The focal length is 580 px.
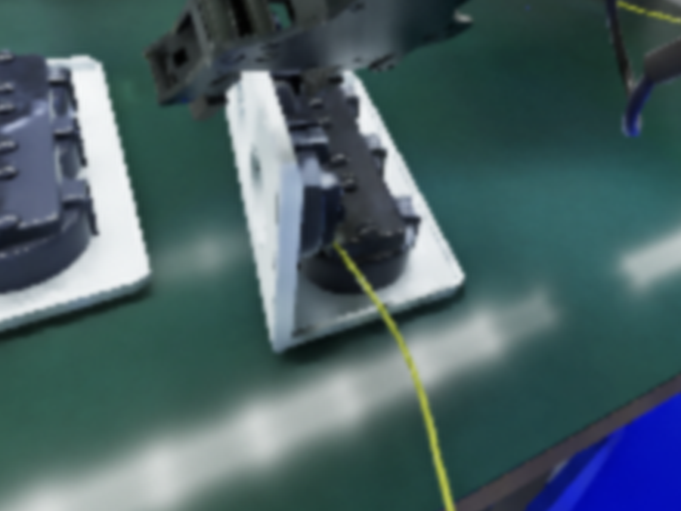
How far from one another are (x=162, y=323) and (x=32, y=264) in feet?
0.175

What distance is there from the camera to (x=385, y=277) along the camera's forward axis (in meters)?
0.253

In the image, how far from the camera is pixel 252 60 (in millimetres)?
146

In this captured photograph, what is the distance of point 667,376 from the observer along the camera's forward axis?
240mm

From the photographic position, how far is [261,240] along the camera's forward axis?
242 millimetres

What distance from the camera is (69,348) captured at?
239 mm

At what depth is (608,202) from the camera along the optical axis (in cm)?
30.8

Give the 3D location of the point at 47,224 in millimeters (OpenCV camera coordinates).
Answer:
(-108, -18, 240)

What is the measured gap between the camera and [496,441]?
22.2cm

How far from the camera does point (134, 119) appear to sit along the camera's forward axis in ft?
1.081

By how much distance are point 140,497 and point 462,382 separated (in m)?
0.112

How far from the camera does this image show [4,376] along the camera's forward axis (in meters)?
0.231

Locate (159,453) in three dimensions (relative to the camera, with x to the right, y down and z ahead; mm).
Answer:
(-54, 57, 216)

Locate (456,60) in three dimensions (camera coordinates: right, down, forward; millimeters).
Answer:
(90, -150, 402)
